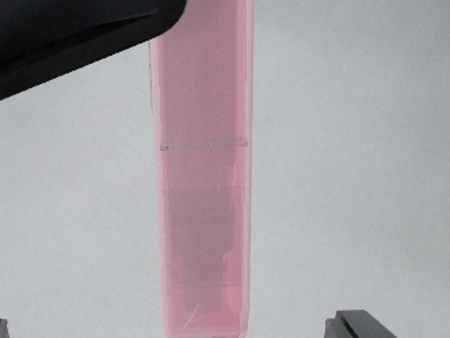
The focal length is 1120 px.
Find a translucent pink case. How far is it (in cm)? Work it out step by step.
Position in the image: (193, 246)
Endpoints: (153, 124), (251, 126)
Size in the image = √((251 - 153)² + (126 - 124)²) = 98 px
True size ≈ 1.4 cm
Distance from the camera = focal length × true size / size in the image = 1120 × 1.4 / 98 = 16.0 cm
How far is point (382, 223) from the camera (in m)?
0.32
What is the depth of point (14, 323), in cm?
45.6
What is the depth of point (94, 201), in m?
0.40
